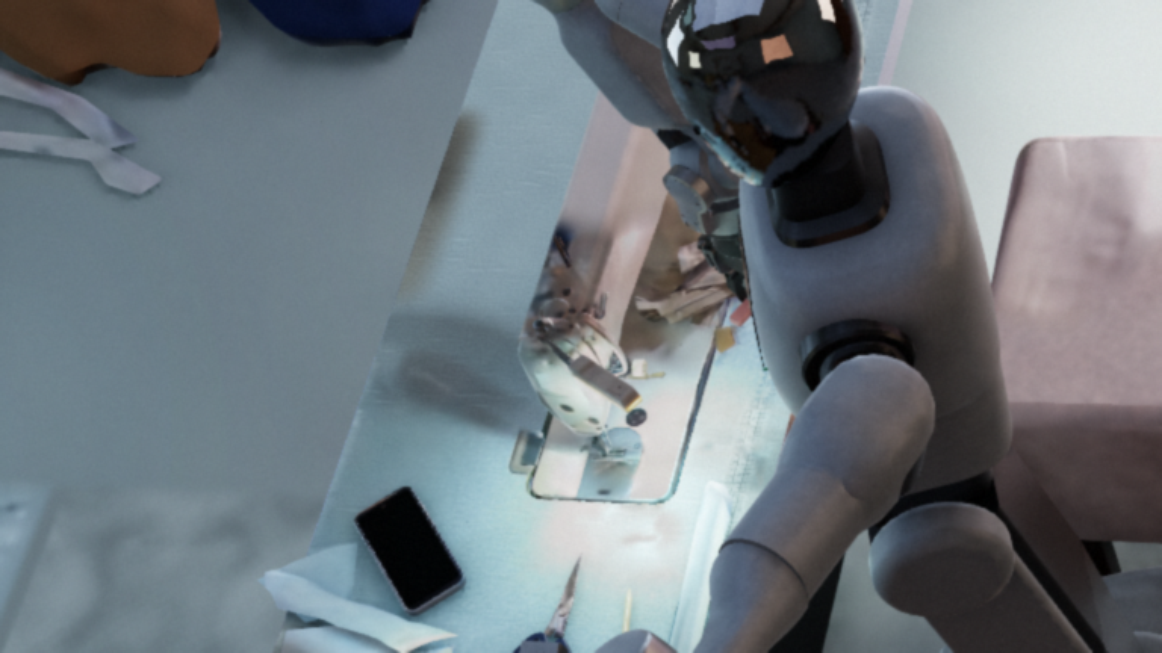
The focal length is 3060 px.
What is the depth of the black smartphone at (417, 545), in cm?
340.5
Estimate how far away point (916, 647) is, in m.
4.044
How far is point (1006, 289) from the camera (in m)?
3.774
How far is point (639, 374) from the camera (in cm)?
338.2
